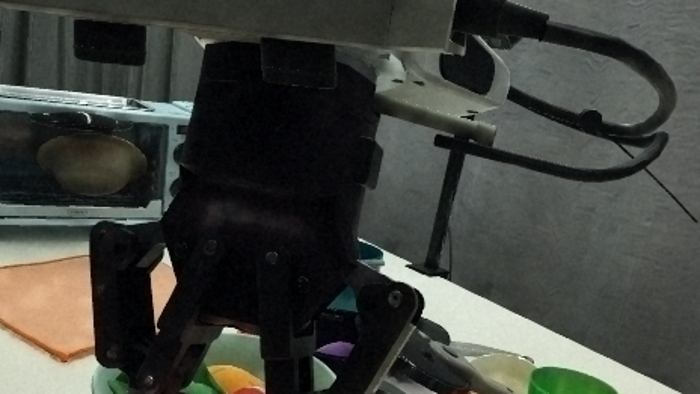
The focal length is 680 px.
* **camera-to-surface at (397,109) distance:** 263mm
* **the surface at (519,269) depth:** 1266mm
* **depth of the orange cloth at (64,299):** 797mm
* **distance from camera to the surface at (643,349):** 1062mm
